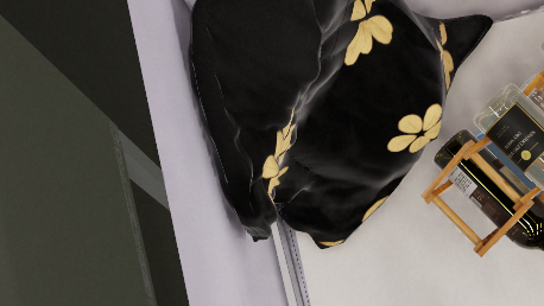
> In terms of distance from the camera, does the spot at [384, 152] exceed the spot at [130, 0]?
yes
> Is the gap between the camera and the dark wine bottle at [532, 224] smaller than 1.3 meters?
no
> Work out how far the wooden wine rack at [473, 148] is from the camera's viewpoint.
around 1.74 meters
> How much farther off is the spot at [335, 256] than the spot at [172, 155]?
around 0.81 meters
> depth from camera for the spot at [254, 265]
around 1.65 meters
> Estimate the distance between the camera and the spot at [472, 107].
around 2.00 meters
